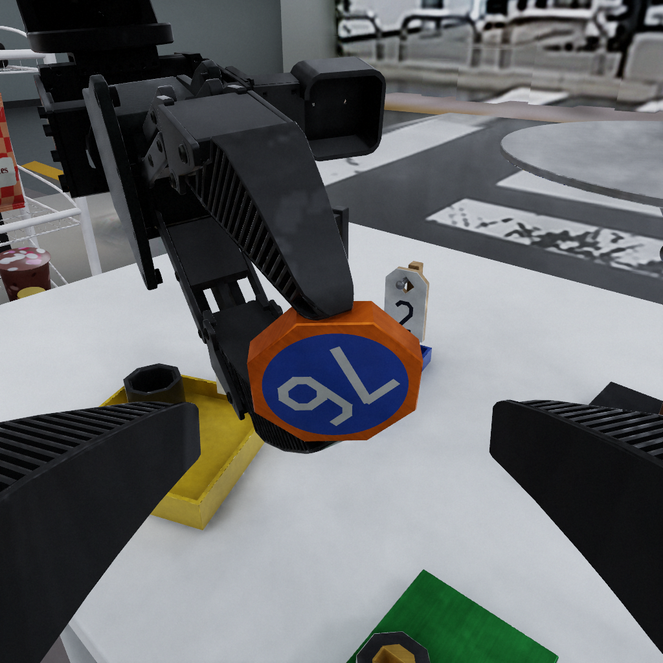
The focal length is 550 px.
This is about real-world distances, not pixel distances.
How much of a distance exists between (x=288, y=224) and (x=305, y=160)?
0.018 metres

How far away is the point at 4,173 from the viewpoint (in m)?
1.152

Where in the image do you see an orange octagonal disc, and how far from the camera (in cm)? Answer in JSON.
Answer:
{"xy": [358, 381], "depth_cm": 14.2}

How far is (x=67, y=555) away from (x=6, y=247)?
1496 mm

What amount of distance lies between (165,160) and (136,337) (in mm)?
397

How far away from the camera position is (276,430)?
182 mm

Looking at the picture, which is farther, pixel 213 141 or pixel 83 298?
pixel 83 298

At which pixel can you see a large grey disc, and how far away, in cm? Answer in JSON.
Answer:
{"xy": [597, 152], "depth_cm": 22.1}

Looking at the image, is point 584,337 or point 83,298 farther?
point 83,298

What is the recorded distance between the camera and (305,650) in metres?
0.266

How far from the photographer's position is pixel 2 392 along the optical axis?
1.501 feet

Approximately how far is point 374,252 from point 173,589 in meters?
0.531

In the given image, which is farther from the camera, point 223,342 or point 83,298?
point 83,298

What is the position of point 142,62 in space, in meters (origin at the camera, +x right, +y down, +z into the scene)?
(-0.102, -0.145, 0.298)

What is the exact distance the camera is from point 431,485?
1.190ft

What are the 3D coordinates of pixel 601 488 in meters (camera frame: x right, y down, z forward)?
(0.039, 0.023, 0.080)

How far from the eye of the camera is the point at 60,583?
2.80 inches

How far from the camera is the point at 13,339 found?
53.6 cm

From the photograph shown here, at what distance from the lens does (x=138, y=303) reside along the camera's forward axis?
60.7cm
